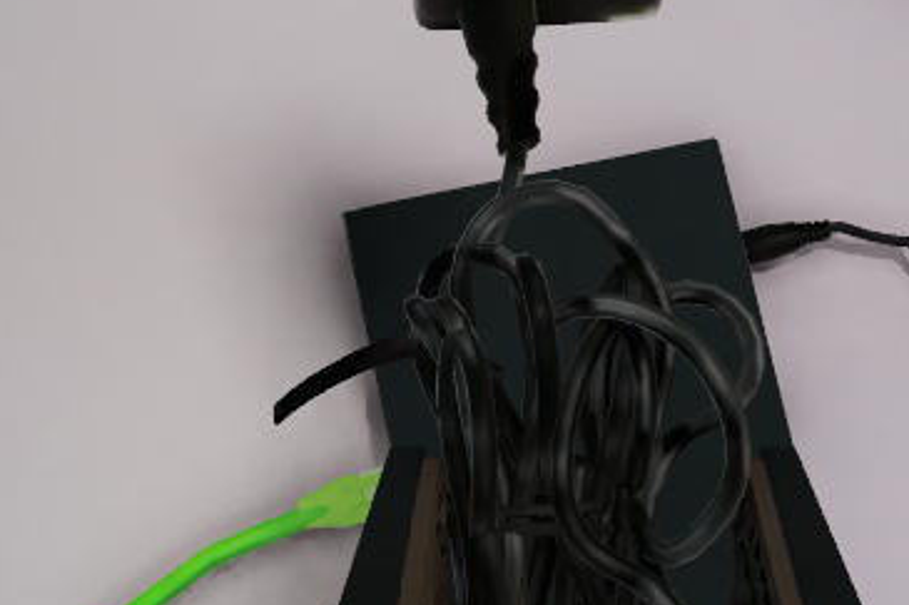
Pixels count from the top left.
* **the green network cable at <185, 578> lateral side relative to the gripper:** left
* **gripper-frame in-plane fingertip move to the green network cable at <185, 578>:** left by 96 millimeters / down by 106 millimeters
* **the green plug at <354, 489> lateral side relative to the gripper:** left
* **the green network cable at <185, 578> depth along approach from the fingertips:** 133 millimeters
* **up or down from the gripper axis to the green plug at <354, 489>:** down
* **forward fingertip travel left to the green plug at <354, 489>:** 146 millimeters
